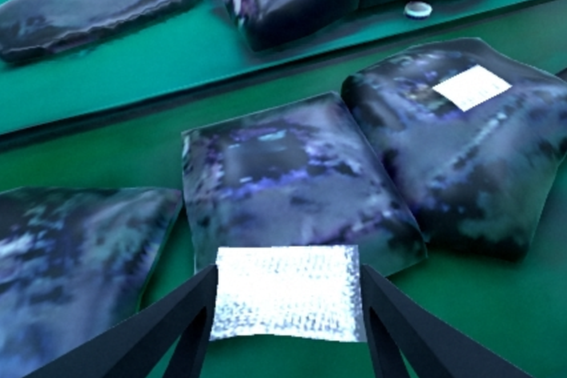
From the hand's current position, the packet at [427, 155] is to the right.
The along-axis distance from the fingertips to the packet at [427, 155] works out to 97 mm.
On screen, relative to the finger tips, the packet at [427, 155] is higher.
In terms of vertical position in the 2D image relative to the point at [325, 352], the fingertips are further up.
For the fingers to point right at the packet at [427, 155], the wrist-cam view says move up.
